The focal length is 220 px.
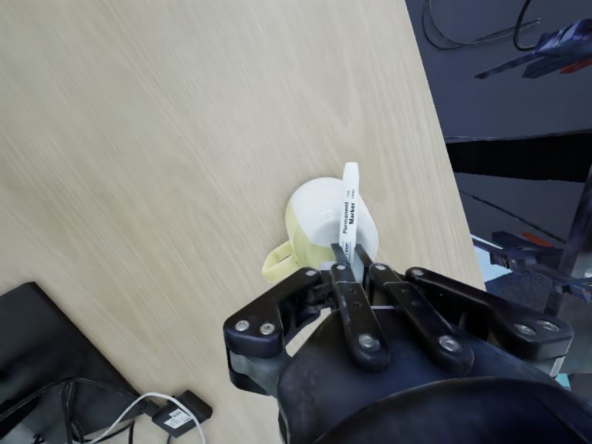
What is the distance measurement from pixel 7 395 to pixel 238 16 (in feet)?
2.198

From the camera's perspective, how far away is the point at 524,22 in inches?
32.81

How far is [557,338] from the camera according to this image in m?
0.075

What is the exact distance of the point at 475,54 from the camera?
2.839 feet

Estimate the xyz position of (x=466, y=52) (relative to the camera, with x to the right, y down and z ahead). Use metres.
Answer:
(0.670, -0.667, 0.864)

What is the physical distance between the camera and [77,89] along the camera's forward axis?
0.245 metres

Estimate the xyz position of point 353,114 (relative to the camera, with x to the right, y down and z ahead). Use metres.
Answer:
(0.064, -0.120, 0.246)

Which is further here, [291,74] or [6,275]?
[6,275]

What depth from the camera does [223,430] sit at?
40.0 centimetres

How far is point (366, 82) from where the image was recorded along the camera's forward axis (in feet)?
0.778

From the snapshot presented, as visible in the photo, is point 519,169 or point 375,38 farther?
point 519,169

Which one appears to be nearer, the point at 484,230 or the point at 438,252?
the point at 438,252

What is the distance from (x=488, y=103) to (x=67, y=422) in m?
1.514

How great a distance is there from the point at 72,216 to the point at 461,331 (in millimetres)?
413

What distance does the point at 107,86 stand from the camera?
244 mm

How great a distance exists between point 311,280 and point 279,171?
180mm

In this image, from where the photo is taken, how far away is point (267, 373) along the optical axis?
74 mm
